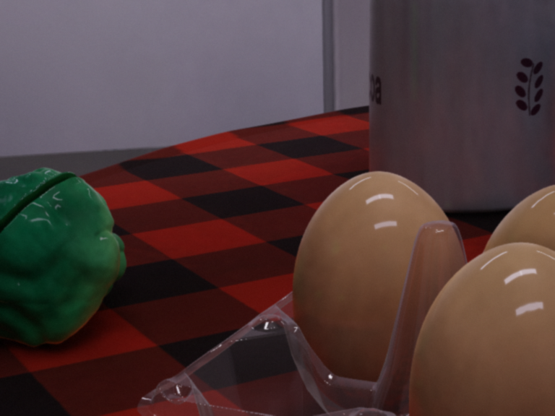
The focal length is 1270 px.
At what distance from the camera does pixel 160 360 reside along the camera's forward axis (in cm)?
38.4

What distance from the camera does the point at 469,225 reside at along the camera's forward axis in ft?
1.68

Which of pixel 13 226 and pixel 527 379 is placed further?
pixel 13 226

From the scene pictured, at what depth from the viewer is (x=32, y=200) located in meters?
0.39

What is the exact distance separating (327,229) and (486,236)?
0.20 meters

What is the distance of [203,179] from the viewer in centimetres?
60.2

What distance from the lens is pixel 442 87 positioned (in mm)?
516

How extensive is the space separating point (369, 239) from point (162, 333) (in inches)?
4.84

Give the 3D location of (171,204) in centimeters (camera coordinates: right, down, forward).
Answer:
(-4.7, -0.2, 56.0)

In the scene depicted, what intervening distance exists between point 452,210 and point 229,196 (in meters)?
0.10

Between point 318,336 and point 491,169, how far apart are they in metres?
0.23

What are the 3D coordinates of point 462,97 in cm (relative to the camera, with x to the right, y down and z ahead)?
(7.5, -4.5, 51.5)

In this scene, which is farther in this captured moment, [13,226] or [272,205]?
[272,205]

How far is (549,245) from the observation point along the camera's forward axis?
0.934 feet

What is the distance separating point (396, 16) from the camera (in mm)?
521

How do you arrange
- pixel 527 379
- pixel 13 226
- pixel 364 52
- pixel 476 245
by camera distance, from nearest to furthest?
pixel 527 379 → pixel 13 226 → pixel 476 245 → pixel 364 52

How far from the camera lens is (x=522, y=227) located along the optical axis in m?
0.29

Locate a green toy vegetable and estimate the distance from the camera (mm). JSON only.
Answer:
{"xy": [36, 253], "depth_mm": 381}
